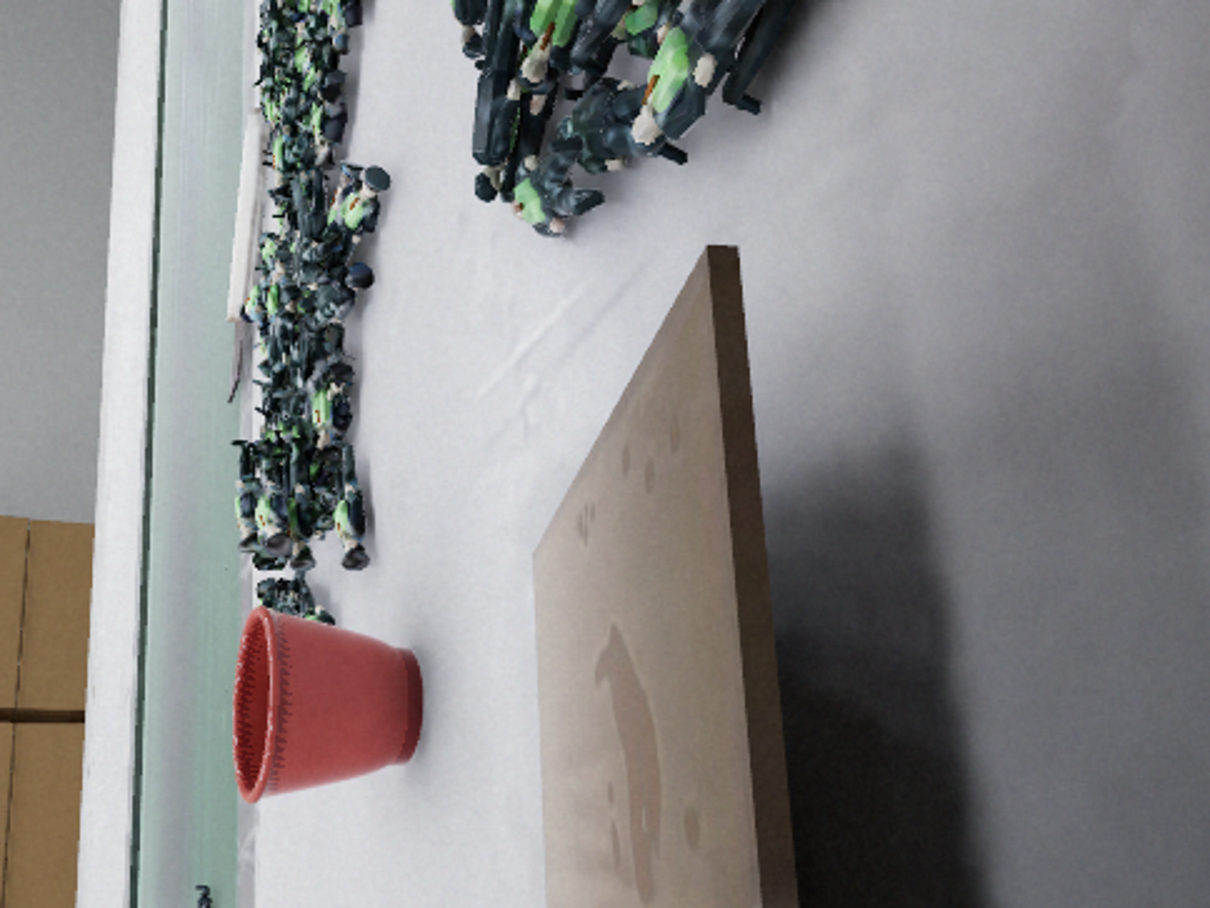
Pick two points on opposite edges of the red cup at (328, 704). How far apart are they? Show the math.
True size ≈ 3.1 cm
Edge pixels: (328, 625), (328, 784)
Apparent size = 784 − 625 = 159 px
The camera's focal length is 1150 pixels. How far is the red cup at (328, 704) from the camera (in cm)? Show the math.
Distance = focal length × true size / apparent size = 1150 × 3.1 / 159 = 22.4 cm
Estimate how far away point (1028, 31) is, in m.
0.101
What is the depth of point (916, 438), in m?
0.111
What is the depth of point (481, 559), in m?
0.210
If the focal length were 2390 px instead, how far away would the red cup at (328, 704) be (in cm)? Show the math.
Distance = focal length × true size / apparent size = 2390 × 3.1 / 159 = 46.6 cm
